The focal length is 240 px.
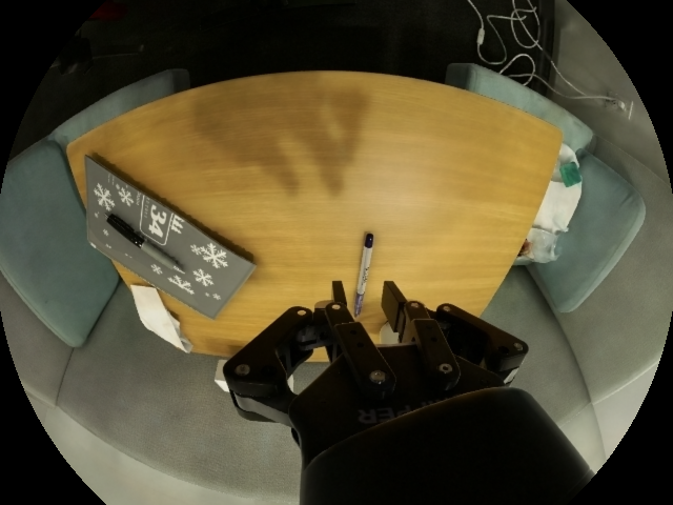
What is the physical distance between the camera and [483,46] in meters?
0.562

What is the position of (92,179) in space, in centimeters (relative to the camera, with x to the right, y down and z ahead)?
(-29.9, -8.9, 16.5)

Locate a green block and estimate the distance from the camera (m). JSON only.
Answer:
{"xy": [567, 173], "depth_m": 0.375}

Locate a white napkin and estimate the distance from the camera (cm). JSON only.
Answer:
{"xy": [151, 300], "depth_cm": 30.9}

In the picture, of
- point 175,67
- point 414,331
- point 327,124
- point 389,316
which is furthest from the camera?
point 175,67

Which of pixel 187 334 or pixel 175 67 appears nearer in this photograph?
pixel 187 334

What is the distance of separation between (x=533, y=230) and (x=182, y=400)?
1062mm

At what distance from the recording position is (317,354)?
0.425 meters

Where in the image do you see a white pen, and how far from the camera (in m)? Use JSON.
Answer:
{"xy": [360, 287], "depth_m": 0.293}

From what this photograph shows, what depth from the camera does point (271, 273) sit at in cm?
28.5

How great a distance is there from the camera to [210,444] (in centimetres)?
34.9

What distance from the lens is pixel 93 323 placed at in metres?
0.486

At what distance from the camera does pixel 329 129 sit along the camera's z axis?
0.183m

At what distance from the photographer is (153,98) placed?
353 mm

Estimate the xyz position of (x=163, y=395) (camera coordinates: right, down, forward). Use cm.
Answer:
(-44.6, 36.8, 41.1)

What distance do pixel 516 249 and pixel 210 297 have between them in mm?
455

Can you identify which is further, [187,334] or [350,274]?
[187,334]

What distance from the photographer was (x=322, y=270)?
285mm

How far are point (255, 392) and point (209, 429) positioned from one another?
0.540 meters

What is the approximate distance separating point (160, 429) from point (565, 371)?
1.195m
